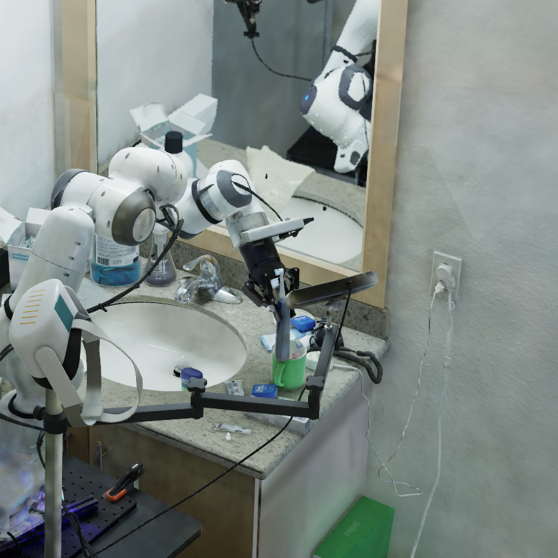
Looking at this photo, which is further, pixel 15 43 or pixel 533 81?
pixel 15 43

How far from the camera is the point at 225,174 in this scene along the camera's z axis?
4.31 meters

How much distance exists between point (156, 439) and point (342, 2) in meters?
0.99

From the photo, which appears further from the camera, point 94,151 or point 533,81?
point 94,151

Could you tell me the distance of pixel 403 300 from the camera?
4.61 metres

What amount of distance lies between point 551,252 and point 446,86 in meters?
0.41

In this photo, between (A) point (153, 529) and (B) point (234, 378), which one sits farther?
(B) point (234, 378)

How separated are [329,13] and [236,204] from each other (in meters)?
0.45

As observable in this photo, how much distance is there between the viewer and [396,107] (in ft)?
14.29

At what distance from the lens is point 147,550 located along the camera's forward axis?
4102 mm

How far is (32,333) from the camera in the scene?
3.41m

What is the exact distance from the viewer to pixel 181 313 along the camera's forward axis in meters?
4.81

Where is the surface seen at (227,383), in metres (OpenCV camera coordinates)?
(-0.111, 0.227, 4.494)

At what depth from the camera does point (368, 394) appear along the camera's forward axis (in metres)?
4.76

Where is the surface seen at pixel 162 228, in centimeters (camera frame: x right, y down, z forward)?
(-26.6, -11.5, 475.3)

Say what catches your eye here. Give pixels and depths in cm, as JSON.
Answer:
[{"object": "electric toothbrush", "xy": [284, 343], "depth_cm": 439.7}]

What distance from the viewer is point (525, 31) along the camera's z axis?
413.6 centimetres

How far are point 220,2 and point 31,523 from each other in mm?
1204
